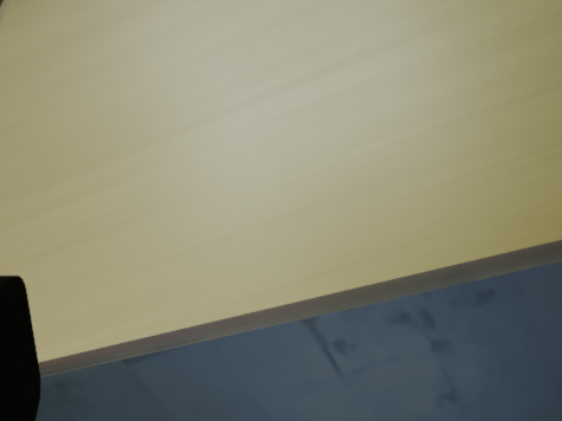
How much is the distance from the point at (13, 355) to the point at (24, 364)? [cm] 0.3 centimetres.
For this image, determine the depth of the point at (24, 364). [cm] 7.0 centimetres.
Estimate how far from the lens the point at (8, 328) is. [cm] 6.6 centimetres.
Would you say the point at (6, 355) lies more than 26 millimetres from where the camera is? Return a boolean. True
